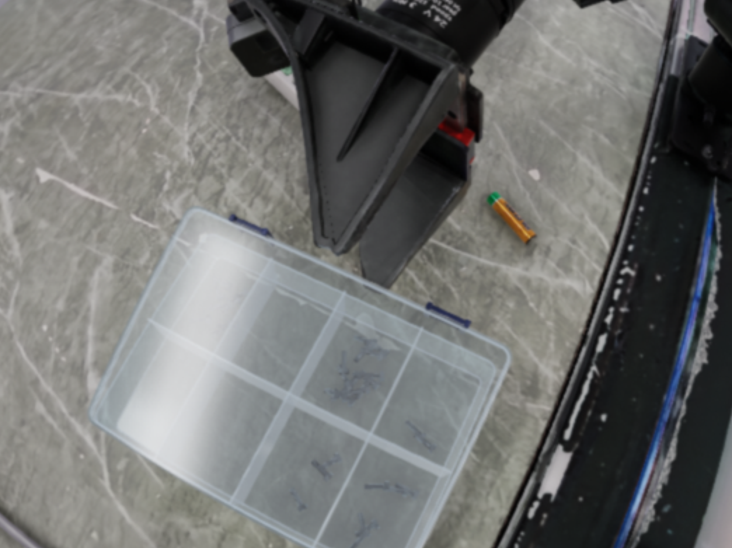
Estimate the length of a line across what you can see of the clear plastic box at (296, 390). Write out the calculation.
Actual size ≈ 13.5 cm
Edges: (236, 512), (355, 274)
Apparent size = √((355 - 236)² + (512 - 274)²) = 266 px
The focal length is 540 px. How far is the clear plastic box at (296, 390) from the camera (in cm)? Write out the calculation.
Depth = focal length · actual size / apparent size = 540 · 13.5 / 266 = 27.4 cm
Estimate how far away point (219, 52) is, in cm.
41.4
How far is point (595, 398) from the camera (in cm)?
32.1
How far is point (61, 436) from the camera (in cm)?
30.0
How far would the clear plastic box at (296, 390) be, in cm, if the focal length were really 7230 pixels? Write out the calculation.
Depth = focal length · actual size / apparent size = 7230 · 13.5 / 266 = 366.9 cm
